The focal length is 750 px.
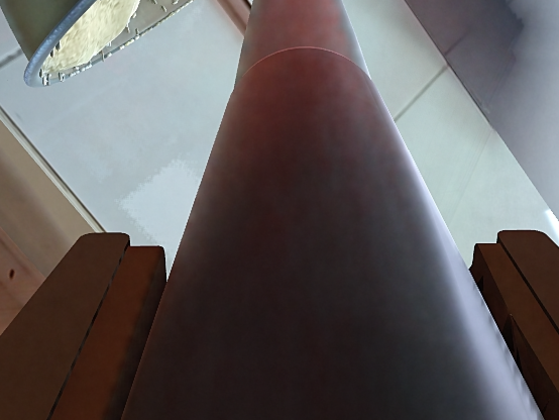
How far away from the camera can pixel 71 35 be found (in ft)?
1.71

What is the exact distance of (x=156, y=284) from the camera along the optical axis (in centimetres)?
6.1

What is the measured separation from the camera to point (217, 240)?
0.06m

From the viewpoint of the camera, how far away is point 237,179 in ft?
0.21

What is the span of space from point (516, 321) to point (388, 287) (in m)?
0.01

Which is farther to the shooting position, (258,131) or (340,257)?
(258,131)

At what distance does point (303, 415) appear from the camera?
3.5 centimetres

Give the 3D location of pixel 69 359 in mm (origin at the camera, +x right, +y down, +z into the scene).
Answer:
(-13, 9, 48)

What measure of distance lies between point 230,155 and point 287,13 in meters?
0.06

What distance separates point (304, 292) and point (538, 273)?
0.02 metres

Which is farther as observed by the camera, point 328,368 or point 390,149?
point 390,149

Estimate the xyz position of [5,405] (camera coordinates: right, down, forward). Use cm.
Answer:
(-1.6, 1.1, 4.4)

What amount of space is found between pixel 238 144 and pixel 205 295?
28mm

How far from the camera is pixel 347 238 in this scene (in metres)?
0.05

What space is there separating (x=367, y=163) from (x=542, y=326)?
0.069 feet

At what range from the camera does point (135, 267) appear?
0.199 ft

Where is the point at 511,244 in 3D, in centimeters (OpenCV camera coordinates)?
(2.0, 0.3, 6.3)

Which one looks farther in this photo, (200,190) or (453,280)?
(200,190)

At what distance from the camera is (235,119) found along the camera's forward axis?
0.08 metres

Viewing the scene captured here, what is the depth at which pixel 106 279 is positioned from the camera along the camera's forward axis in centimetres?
5.8
